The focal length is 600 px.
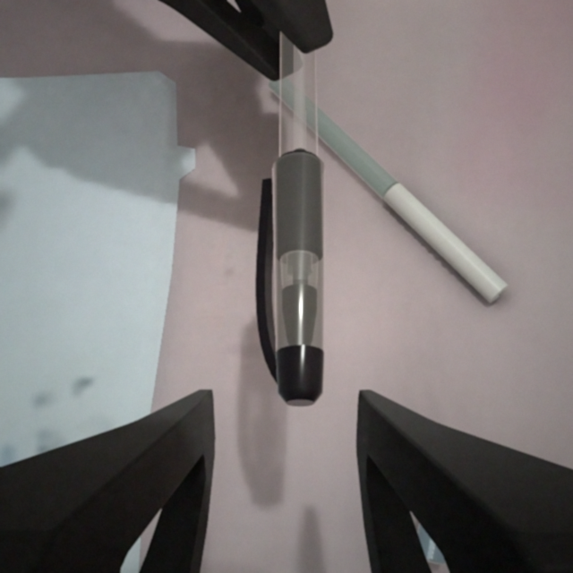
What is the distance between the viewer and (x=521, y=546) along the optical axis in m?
0.046

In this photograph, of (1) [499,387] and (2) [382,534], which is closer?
(2) [382,534]

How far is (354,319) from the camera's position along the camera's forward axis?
0.212 metres

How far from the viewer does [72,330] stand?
0.207 m

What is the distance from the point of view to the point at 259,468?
190mm

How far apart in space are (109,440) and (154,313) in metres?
0.136

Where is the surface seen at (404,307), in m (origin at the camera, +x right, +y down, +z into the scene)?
(0.042, 0.008, 0.213)

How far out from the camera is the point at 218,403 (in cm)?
19.9

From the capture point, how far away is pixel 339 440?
0.194m

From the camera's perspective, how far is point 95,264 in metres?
0.218

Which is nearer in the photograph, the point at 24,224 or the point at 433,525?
the point at 433,525

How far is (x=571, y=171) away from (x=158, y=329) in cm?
17.2

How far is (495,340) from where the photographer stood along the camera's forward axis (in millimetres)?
208

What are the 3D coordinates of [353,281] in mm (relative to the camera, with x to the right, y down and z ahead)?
(24, -2, 218)

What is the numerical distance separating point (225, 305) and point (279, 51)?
88 mm

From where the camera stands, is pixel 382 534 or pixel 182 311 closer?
pixel 382 534

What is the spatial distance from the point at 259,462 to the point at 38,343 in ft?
0.284

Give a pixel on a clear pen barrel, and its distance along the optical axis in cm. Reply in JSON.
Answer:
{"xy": [303, 134], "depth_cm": 14.8}
